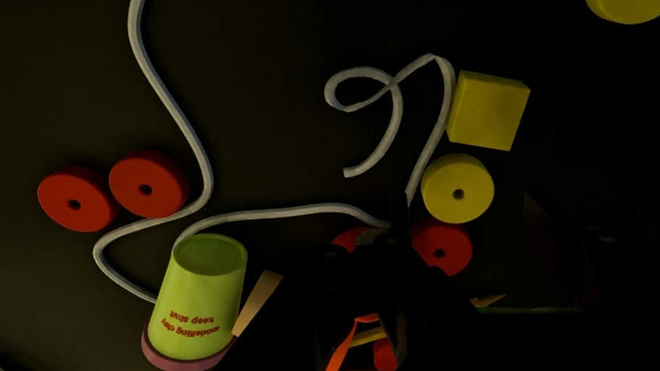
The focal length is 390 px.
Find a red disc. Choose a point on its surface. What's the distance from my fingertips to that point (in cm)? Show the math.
Where the fingertips would meet: pixel (463, 209), depth ≈ 16.7 cm
Red disc: pixel (76, 199), depth ≈ 19.4 cm
Forward = object depth - fingertip depth = 19.4 - 16.7 = 2.7 cm
Right of the fingertips ≈ -18.5 cm
Down from the fingertips ≈ -0.1 cm
Straight-line distance = sqrt(forward^2 + right^2 + down^2) = sqrt(2.7^2 + (-18.5)^2 + (-0.1)^2) = 18.7 cm
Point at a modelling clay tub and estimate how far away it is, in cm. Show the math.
Pixel: (198, 333)
Opposite edges: (162, 284), (238, 309)
Size in the image = sqrt((238 - 162)^2 + (309 - 284)^2) = 80 px
Actual size ≈ 4.0 cm
Distance = focal length * actual size / size in the image = 390 * 4.0 / 80 = 19.5 cm
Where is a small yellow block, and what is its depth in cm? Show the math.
Pixel: (482, 105)
Opposite edges: (479, 146), (496, 76)
Size in the image = sqrt((496 - 479)^2 + (146 - 76)^2) = 72 px
Actual size ≈ 3.1 cm
Distance = focal length * actual size / size in the image = 390 * 3.1 / 72 = 16.8 cm
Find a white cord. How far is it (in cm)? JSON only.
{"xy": [135, 33], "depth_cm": 16.4}
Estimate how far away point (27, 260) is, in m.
0.227
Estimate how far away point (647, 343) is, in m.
0.074
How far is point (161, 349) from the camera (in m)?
0.191
